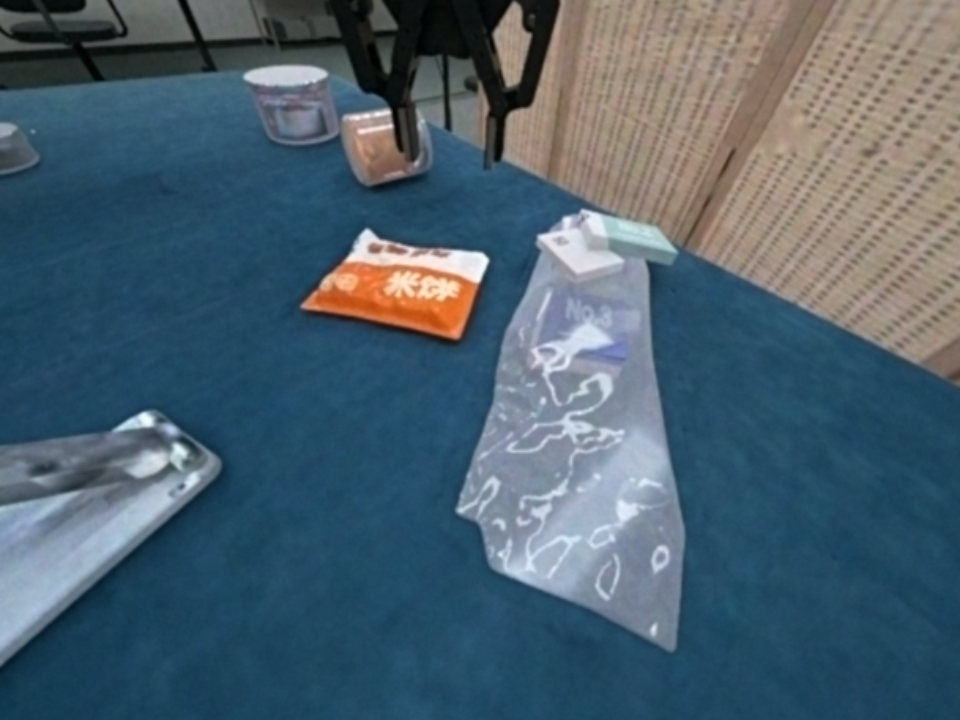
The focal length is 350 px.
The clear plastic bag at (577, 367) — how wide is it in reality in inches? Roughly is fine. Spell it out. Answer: Four inches
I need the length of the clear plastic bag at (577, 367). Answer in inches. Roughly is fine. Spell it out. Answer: Seven inches
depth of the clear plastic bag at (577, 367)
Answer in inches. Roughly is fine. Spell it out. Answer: Eight inches
